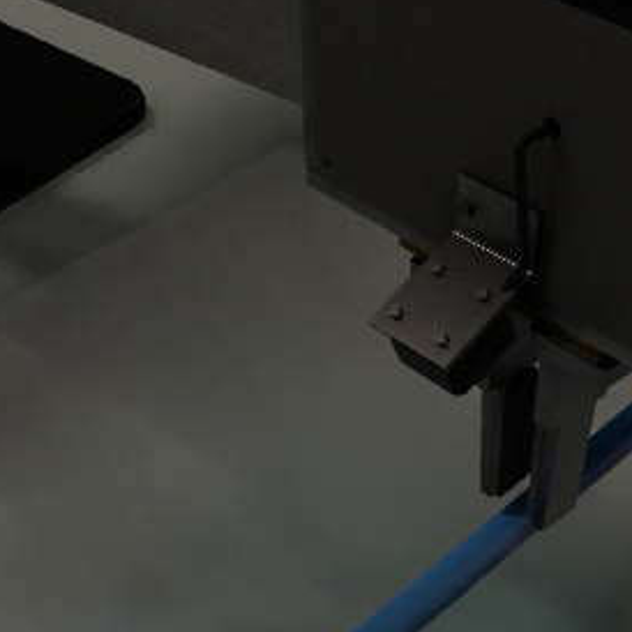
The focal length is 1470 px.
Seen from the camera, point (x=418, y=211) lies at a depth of 15.6 in.
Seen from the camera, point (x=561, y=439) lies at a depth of 16.2 in.
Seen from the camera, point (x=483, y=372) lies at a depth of 14.7 in.
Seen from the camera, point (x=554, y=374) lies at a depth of 15.5 in.
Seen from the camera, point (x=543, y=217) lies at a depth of 14.1 in.
